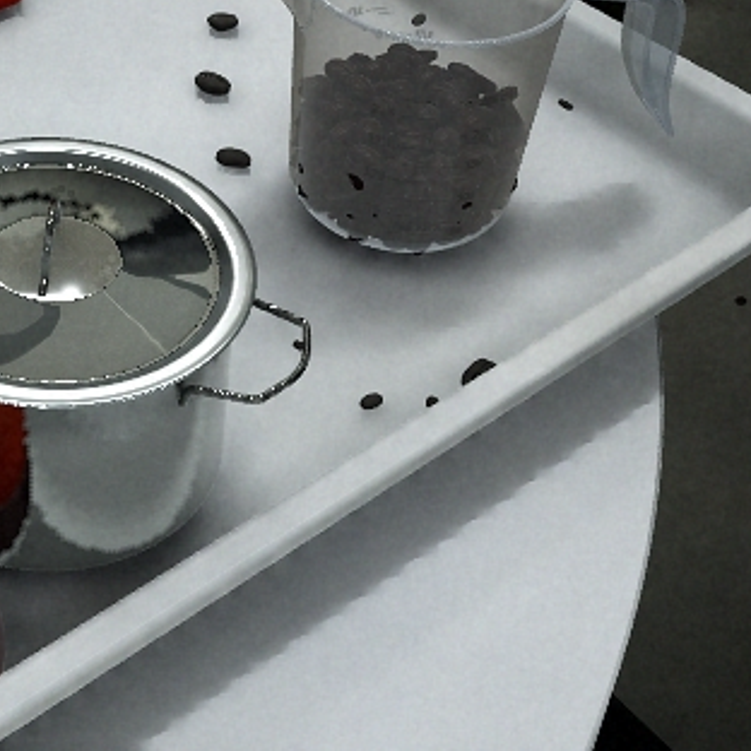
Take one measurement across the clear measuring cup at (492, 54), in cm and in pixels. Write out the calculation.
Real size ≈ 11.8 cm
Opposite edges: (291, 93), (685, 18)
Size in pixels = √((685 - 291)² + (93 - 18)²) = 401 px
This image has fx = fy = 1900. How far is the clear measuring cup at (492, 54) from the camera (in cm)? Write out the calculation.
Depth = focal length · real size / size in pixels = 1900 · 11.8 / 401 = 55.9 cm
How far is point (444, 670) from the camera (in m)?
0.473
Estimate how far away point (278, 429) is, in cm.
52.4
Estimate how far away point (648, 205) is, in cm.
60.9
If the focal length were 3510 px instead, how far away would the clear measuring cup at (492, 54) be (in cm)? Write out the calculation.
Depth = focal length · real size / size in pixels = 3510 · 11.8 / 401 = 103.3 cm
